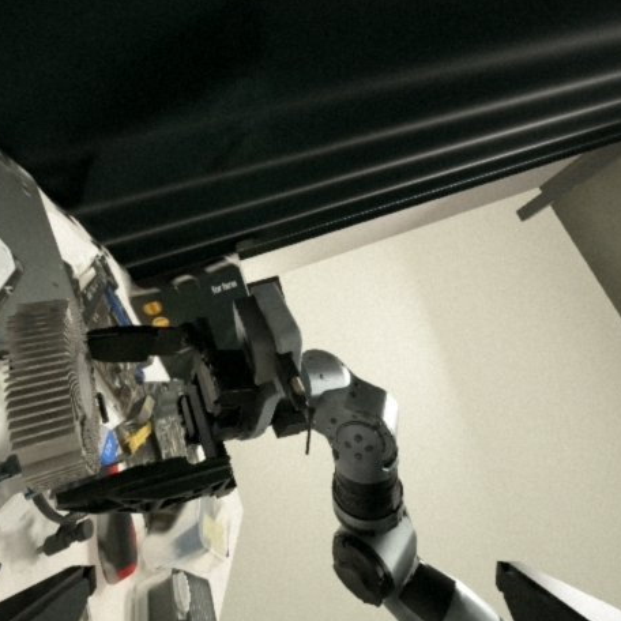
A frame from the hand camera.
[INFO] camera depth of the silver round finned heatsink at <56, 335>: 0.135 meters
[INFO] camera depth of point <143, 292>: 0.671 meters
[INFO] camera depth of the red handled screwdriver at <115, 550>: 0.314 meters
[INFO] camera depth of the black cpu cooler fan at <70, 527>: 0.259 meters
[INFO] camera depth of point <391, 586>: 0.295 meters
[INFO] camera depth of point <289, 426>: 0.233 meters
